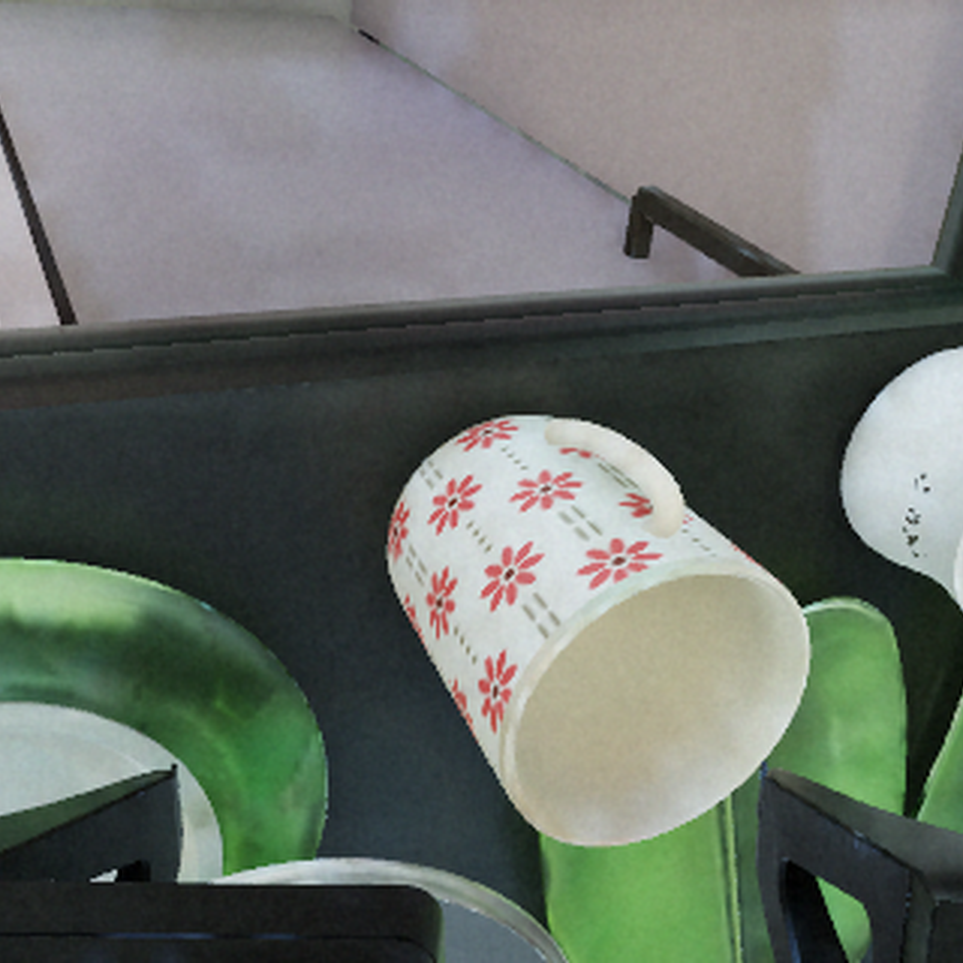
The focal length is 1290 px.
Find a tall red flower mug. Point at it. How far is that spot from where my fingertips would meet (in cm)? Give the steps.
Where the fingertips would meet: at (467, 805), depth ≈ 21.0 cm
Tall red flower mug: at (543, 603), depth ≈ 28.7 cm
Ahead = object depth - fingertip depth = 28.7 - 21.0 = 7.7 cm
Right of the fingertips ≈ 1.5 cm
Down from the fingertips ≈ -2.6 cm
Straight-line distance = sqrt(ahead^2 + right^2 + down^2) = sqrt(7.7^2 + 1.5^2 + (-2.6)^2) = 8.3 cm
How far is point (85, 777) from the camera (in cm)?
35.3
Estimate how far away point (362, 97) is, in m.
0.83
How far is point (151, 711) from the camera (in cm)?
36.0
